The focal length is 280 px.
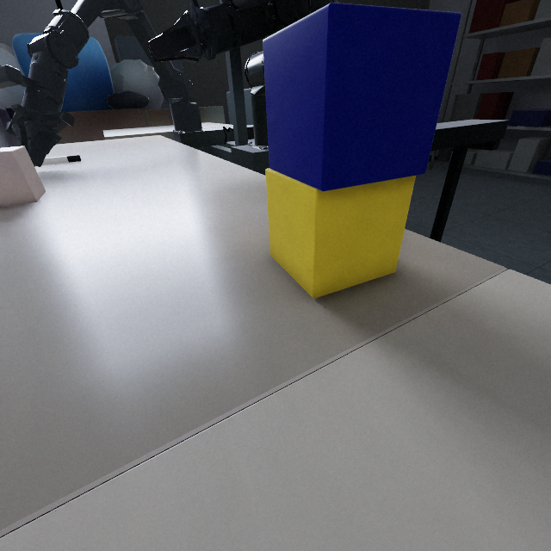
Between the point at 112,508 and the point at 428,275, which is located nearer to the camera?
the point at 112,508

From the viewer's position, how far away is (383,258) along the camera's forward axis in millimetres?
163

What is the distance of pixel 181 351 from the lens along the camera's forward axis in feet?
0.41

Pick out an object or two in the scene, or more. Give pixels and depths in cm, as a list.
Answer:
- blue cube (358, 58): 10.0 cm
- yellow cube (335, 221): 13.6 cm

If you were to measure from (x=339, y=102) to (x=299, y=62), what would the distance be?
26 millimetres

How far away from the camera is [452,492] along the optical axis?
77 mm

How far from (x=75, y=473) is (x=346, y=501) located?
0.267 feet

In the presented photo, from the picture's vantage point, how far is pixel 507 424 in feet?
0.30

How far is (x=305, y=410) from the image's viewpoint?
100 mm

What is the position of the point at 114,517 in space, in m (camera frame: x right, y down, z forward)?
(-0.044, 0.066, 0.076)

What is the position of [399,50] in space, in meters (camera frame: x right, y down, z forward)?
(0.046, -0.084, 0.104)

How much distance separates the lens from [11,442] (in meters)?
0.09

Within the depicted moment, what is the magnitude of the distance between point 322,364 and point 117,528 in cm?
8.0

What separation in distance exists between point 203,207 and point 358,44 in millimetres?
235

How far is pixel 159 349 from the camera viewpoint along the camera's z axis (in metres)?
0.13

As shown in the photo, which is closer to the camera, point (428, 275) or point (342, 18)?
point (342, 18)

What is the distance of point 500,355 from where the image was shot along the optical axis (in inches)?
4.58

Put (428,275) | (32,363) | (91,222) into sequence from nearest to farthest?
1. (32,363)
2. (428,275)
3. (91,222)
